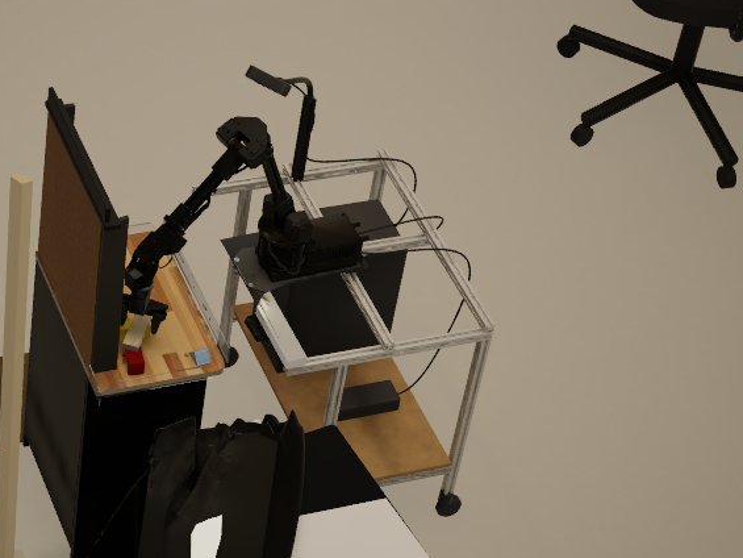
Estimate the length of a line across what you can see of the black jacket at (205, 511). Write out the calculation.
Physical size ≈ 31.1 cm
Endpoints: (126, 494), (295, 531)
Size in the image = sqrt((295 - 126)^2 + (531 - 494)^2) = 173 px
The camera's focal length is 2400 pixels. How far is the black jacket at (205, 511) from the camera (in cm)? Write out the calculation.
Depth = focal length * physical size / size in the image = 2400 * 31.1 / 173 = 431.4 cm
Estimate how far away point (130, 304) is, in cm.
434.5
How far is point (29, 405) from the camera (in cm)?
485.9
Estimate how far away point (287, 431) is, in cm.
434.6
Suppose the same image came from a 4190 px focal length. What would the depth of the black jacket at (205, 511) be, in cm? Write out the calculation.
Depth = focal length * physical size / size in the image = 4190 * 31.1 / 173 = 753.2 cm
